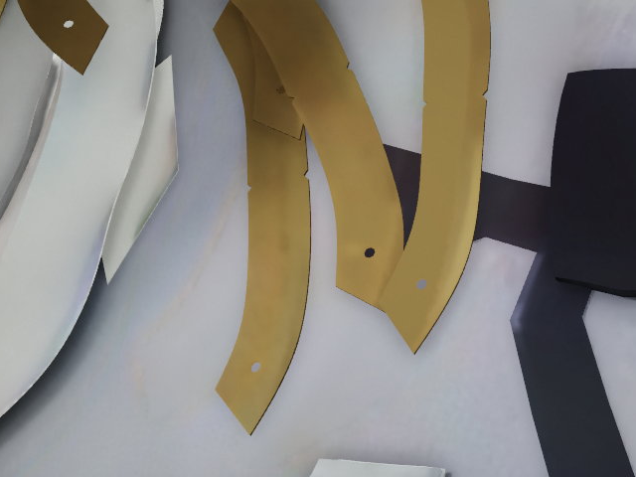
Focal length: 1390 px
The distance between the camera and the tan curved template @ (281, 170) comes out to 63 cm.
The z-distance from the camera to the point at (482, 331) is 56 cm.
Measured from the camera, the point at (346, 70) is 63 cm away.
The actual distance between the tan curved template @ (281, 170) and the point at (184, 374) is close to 10 cm.
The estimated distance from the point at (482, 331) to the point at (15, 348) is 22 cm.
